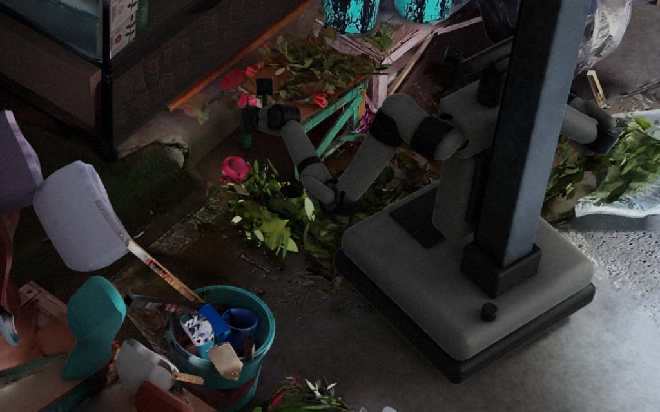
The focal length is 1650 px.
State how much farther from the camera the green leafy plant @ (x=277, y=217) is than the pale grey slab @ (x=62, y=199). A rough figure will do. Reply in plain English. The front-to-back separation from the pale grey slab @ (x=62, y=199) back to the green leafy plant @ (x=277, y=217) is 0.7 metres.
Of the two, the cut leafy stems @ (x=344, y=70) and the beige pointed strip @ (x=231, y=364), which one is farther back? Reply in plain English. From the camera's viewpoint, the farther of the cut leafy stems @ (x=344, y=70) and the beige pointed strip @ (x=231, y=364) is the cut leafy stems.
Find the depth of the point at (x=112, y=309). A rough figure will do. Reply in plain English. Looking through the camera, the point at (x=112, y=309) is about 3.6 metres away.
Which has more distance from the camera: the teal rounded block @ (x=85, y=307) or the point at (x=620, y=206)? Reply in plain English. As for the point at (x=620, y=206) and the teal rounded block @ (x=85, y=307), the farther away is the point at (x=620, y=206).
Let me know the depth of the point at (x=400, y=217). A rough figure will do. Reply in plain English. The point at (x=400, y=217) lies at roughly 4.2 metres from the camera.
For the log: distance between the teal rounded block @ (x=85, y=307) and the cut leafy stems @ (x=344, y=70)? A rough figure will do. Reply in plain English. distance from the teal rounded block @ (x=85, y=307) to the cut leafy stems @ (x=344, y=70) is roughly 1.1 metres
